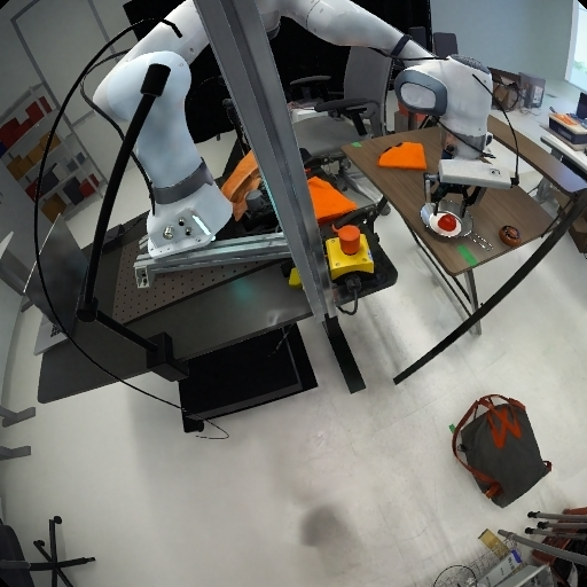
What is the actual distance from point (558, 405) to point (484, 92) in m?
1.344

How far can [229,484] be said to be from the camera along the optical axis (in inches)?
38.84

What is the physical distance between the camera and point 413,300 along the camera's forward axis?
4.227 feet

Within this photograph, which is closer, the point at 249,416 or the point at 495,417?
the point at 495,417

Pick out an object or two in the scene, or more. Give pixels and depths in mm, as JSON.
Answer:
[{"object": "grey bag", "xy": [501, 448], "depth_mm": 707}, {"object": "orange folded cloth", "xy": [412, 153], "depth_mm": 780}, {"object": "yellow emergency stop box", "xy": [355, 259], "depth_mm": 479}]

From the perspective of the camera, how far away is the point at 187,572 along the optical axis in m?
0.747

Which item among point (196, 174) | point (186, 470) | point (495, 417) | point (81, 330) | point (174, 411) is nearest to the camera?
point (196, 174)

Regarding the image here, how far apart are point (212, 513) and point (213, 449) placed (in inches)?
11.77

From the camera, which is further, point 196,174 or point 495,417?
point 495,417

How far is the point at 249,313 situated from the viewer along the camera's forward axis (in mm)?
534

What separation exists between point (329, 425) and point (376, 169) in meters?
0.971

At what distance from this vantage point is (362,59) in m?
1.197

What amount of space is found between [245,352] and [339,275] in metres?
0.708

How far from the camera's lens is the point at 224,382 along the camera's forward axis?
1041 millimetres

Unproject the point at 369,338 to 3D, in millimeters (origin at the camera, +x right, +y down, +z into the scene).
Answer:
(346, 205, 1235)

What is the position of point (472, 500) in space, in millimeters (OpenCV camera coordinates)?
(708, 816, 736)

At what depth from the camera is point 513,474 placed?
629mm

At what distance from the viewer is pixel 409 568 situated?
64.3 centimetres
